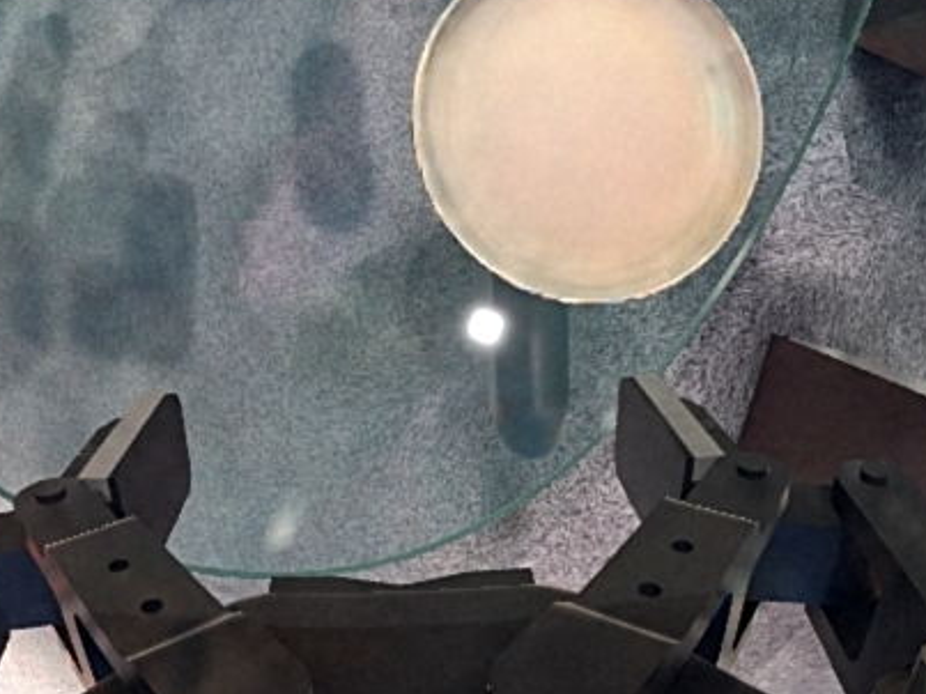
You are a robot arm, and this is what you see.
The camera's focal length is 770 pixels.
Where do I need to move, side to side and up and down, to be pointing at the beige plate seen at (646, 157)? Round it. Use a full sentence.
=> To line the gripper up with the beige plate seen at (646, 157), it should move 14cm right and 3cm up.
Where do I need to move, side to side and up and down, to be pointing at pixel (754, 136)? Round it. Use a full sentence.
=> To line the gripper up with pixel (754, 136), it should move 20cm right and 4cm up.
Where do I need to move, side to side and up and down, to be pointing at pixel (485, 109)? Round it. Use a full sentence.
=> To line the gripper up with pixel (485, 109), it should move 5cm right and 5cm up.
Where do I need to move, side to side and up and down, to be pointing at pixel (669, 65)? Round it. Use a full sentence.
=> To line the gripper up with pixel (669, 65), it should move 15cm right and 8cm up.
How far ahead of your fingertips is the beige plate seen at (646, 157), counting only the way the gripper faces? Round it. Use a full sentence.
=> Looking down the gripper's axis, the fingertips are behind the beige plate seen at (646, 157) by 28cm.
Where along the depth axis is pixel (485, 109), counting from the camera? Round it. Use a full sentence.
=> The camera depth at pixel (485, 109) is 41cm.
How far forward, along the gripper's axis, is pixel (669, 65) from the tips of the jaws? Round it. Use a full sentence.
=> The gripper's remaining advance to be level with pixel (669, 65) is 28cm.
